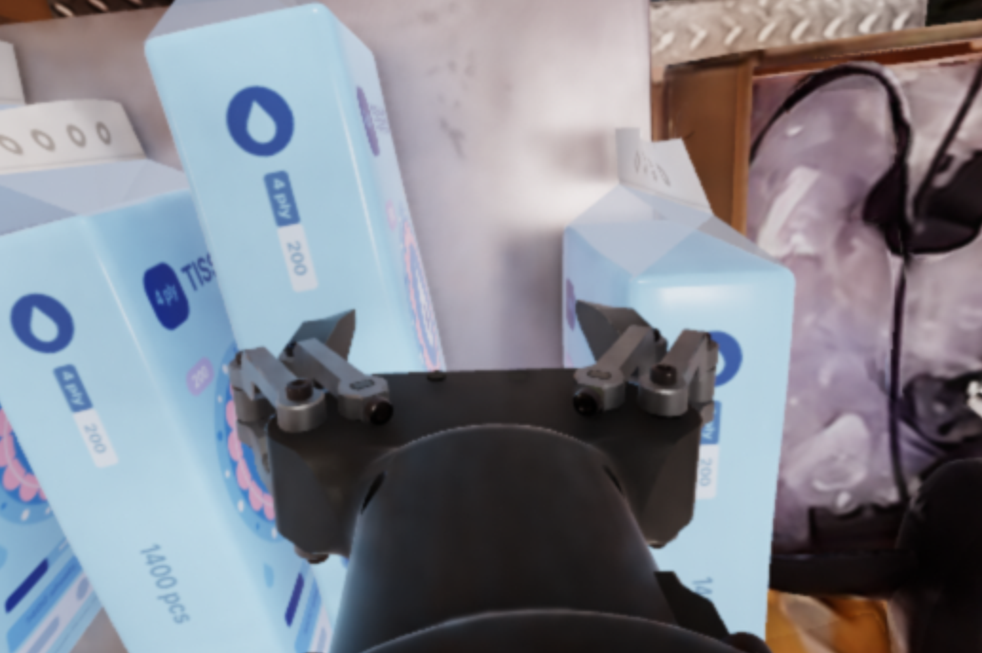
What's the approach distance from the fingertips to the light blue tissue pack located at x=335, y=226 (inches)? Around 1.4 in.
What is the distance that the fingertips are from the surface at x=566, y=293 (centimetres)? Around 19.8 cm.
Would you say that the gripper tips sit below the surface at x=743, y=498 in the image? No.
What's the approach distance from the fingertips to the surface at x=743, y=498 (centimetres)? Around 3.6 cm.
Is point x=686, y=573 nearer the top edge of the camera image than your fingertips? No.
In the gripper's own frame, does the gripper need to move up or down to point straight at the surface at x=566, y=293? Down.
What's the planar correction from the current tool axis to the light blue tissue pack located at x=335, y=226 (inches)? Left by 2.3 in, up by 1.1 in.
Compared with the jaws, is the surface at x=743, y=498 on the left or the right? Right.
